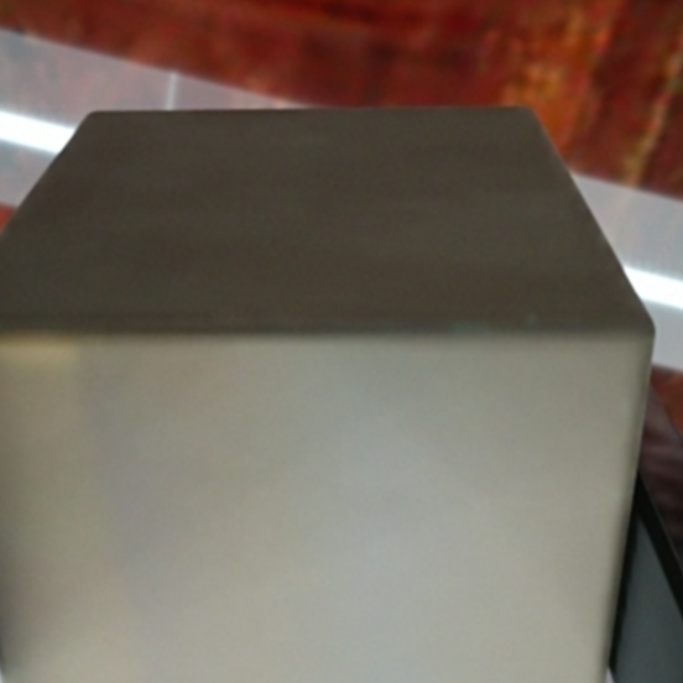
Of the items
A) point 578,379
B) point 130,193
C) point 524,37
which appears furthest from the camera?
point 524,37

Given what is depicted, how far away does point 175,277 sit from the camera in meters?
0.087

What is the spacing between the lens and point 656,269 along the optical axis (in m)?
0.304

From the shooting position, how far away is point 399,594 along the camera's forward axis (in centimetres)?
9.2

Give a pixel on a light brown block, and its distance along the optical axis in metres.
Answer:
[429, 363], 0.081 metres

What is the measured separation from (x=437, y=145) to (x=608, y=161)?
18.0 cm

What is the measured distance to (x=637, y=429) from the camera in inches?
3.32

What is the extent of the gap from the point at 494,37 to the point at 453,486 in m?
0.202

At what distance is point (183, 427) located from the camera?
84 mm

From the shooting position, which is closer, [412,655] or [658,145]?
[412,655]

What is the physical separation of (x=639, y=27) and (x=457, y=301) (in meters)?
0.203

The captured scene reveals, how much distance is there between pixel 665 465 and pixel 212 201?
0.049 metres

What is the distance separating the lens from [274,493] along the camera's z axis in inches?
3.42

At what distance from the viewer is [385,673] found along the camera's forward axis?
0.096 meters

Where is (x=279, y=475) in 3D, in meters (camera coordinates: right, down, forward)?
(-0.005, 0.011, 0.086)

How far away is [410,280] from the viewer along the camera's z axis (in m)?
0.086

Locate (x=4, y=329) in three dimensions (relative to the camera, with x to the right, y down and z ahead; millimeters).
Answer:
(-26, -1, 80)

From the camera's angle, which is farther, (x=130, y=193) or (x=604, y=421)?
(x=130, y=193)
